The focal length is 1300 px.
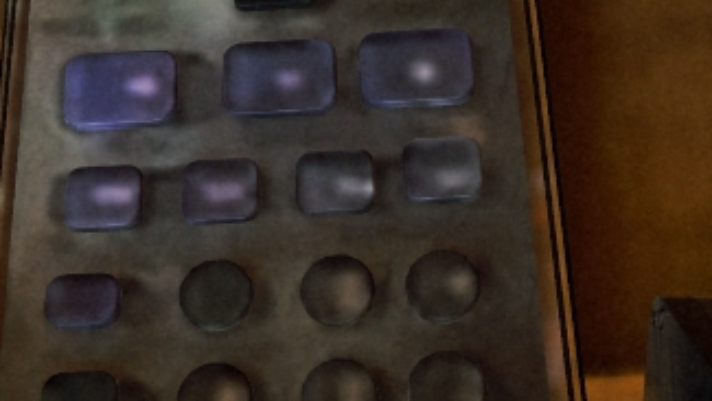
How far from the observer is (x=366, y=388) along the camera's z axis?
0.346 feet

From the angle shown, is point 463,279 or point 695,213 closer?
point 463,279

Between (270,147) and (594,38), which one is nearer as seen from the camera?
(270,147)

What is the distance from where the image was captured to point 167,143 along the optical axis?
0.382ft

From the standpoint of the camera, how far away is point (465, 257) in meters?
0.110

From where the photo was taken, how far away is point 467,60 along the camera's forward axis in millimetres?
118

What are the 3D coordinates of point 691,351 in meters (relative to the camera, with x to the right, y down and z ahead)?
(0.022, 0.010, 0.087)

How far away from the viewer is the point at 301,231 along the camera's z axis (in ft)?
0.369

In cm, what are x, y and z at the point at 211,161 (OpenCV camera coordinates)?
(-1.3, -0.3, 11.4)

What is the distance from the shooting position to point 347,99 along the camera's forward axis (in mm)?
118

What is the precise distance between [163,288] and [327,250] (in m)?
0.014

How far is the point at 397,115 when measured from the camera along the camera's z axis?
117 millimetres

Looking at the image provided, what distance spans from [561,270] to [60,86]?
1.91 inches

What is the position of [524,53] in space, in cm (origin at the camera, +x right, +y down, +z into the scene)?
(1.6, -1.4, 12.0)

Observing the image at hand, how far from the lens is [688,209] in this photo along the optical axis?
13.1cm

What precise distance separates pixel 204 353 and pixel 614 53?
5.9 cm

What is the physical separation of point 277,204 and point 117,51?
0.022 metres

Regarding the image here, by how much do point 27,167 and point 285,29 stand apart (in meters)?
0.027

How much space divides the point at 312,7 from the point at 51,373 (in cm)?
4.2

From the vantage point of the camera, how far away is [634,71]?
0.139m

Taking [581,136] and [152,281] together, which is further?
[581,136]
